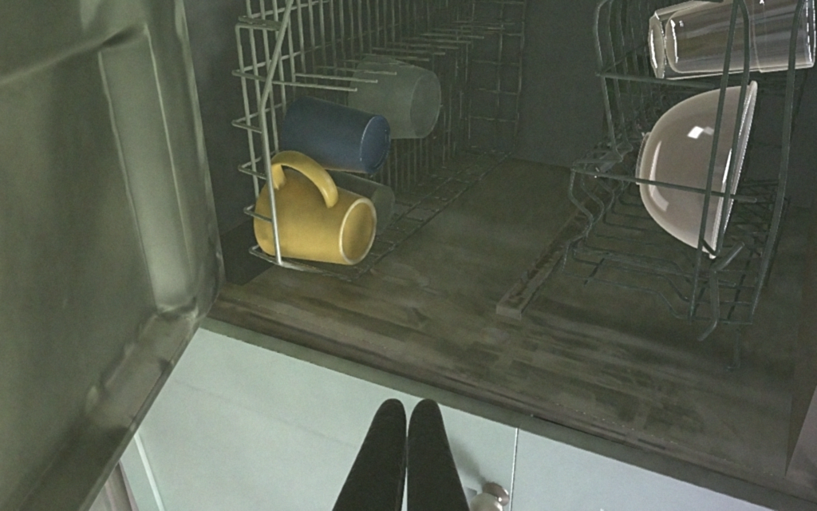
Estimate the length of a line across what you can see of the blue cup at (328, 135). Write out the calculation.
Actual size ≈ 11.0 cm
Opposite edges: (282, 123), (389, 151)
Size in the image = √((389 - 282)² + (151 - 123)²) = 111 px
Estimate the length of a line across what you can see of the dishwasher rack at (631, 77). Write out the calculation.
Actual size ≈ 15.8 cm
Opposite edges: (590, 149), (786, 174)
Size in the image = √((786 - 590)² + (174 - 149)²) = 198 px
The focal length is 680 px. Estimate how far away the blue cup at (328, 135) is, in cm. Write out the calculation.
Distance from the camera = focal length × actual size / size in the image = 680 × 11.0 / 111 = 67.4 cm
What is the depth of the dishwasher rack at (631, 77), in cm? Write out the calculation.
Distance from the camera = focal length × actual size / size in the image = 680 × 15.8 / 198 = 54.3 cm
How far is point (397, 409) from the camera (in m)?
0.15
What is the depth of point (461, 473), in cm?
61.8
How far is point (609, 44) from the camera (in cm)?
56.6
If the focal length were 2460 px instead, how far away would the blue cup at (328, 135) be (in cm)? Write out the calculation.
Distance from the camera = focal length × actual size / size in the image = 2460 × 11.0 / 111 = 243.8 cm
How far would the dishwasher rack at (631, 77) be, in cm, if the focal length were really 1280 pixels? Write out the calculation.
Distance from the camera = focal length × actual size / size in the image = 1280 × 15.8 / 198 = 102.1 cm
